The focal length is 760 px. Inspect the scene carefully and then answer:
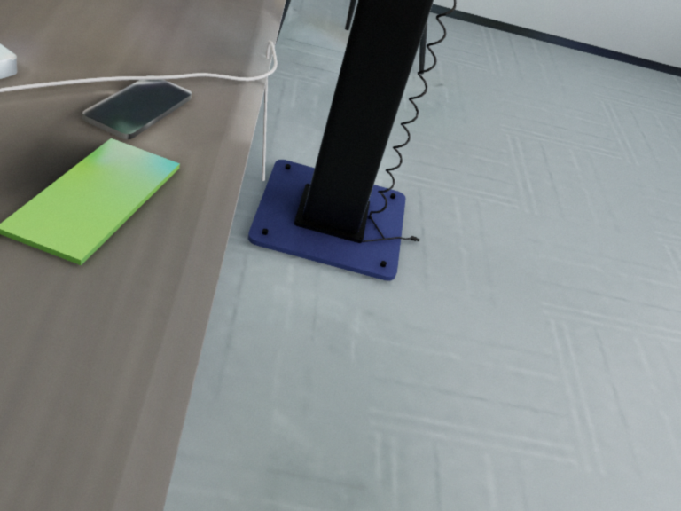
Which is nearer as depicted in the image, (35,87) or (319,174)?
(35,87)

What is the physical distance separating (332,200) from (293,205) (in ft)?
0.544

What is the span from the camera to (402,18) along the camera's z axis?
1755 mm

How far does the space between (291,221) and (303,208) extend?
0.062 metres

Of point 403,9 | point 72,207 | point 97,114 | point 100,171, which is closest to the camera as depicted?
point 72,207

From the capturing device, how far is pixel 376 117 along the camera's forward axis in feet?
6.303

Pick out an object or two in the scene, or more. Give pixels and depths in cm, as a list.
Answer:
- green rectangular slab [116, 164]: 94.2 cm
- black smartphone [127, 109]: 103.7 cm

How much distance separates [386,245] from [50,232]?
1.421 metres

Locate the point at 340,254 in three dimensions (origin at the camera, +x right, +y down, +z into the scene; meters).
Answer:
(0.001, -0.004, 2.098)

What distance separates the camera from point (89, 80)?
1063mm

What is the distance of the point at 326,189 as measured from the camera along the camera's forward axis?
6.810 feet

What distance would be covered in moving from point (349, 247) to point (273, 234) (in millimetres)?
215

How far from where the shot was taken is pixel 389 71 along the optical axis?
6.036 feet

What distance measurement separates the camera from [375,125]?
193.5 centimetres

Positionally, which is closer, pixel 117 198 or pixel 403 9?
pixel 117 198

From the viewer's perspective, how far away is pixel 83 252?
815mm

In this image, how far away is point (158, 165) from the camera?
3.151 ft

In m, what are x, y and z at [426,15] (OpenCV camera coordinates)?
(0.196, -0.549, 1.749)
